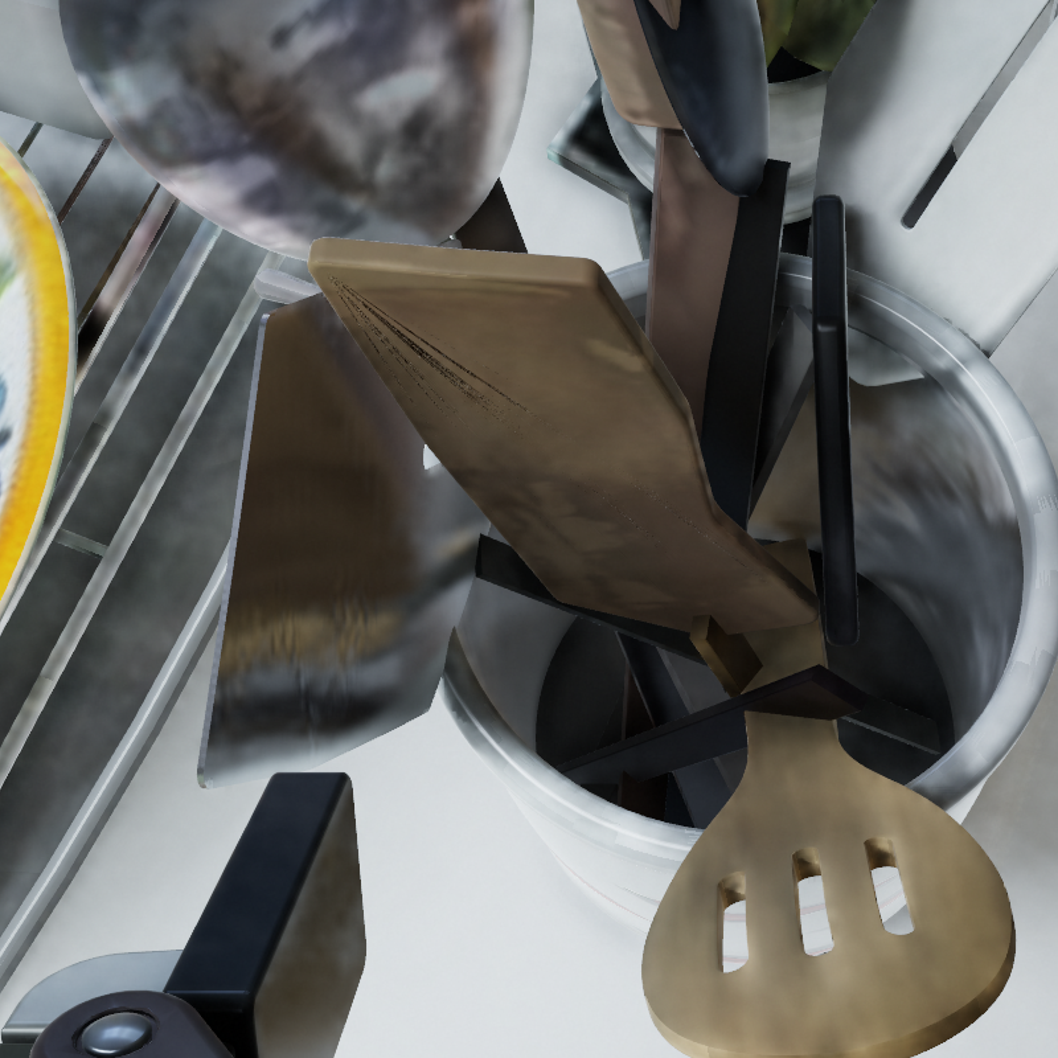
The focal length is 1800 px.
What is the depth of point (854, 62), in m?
0.39
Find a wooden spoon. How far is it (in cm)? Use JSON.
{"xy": [758, 831], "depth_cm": 33.3}
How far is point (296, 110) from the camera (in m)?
0.30
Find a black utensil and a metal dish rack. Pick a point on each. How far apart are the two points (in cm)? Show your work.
Black utensil: at (845, 610), depth: about 37.6 cm
Metal dish rack: at (160, 467), depth: about 54.2 cm
Difference in the image plane: about 19.8 cm
Depth difference = 54.2 - 37.6 = 16.6 cm
Straight-line distance = sqrt(difference in the image plane^2 + depth difference^2) = sqrt(19.8^2 + 16.6^2) = 25.8 cm
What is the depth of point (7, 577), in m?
0.41
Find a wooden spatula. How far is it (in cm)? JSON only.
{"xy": [528, 414], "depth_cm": 31.2}
